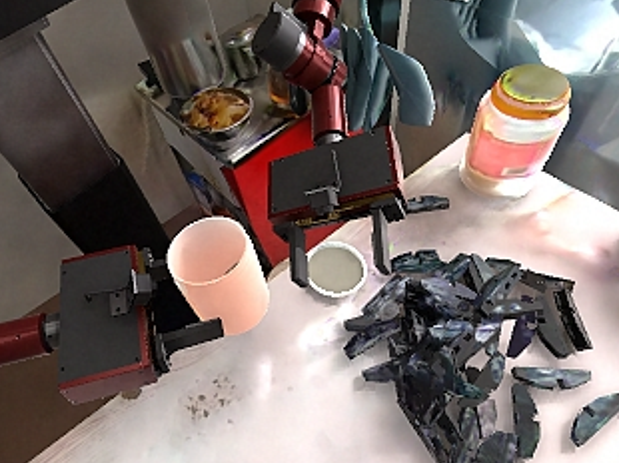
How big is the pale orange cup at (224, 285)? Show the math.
True size ≈ 13.4 cm
Opposite edges: (193, 223), (247, 331)
Size in the image = √((247 − 193)² + (331 − 223)²) = 121 px
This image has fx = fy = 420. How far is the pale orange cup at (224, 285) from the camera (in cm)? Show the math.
Distance from the camera = focal length × true size / size in the image = 420 × 13.4 / 121 = 46.5 cm
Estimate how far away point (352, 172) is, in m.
0.46
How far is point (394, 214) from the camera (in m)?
0.44
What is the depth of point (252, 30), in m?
0.97
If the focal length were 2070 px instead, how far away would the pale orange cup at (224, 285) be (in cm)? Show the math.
Distance from the camera = focal length × true size / size in the image = 2070 × 13.4 / 121 = 229.2 cm
